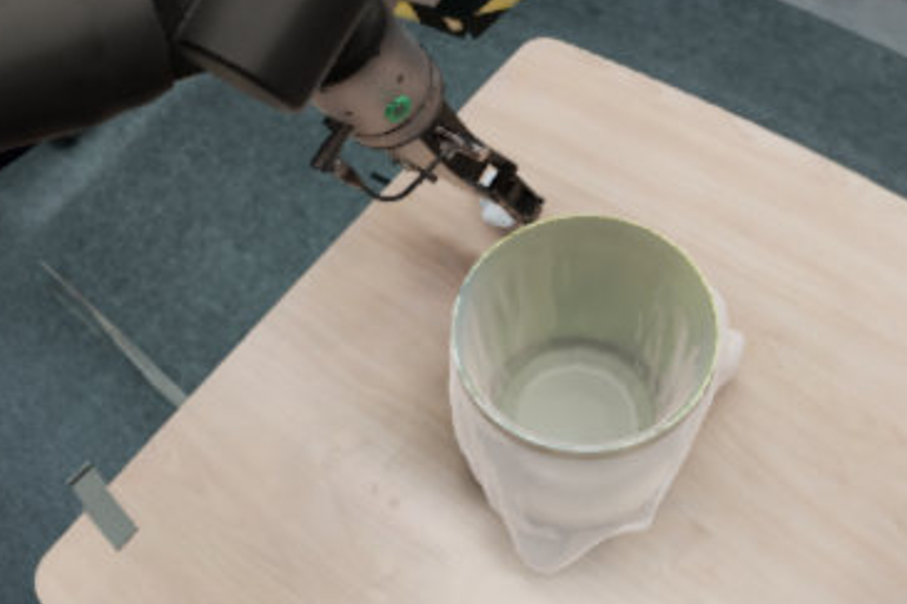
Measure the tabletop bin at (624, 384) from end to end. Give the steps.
Real size ≈ 15.6 cm
Opposite edges: (514, 231), (660, 502)
Size in pixels = sqrt((660 - 514)^2 + (502 - 231)^2) = 308 px
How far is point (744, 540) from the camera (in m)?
0.43
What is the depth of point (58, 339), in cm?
138.3
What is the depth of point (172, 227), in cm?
146.2
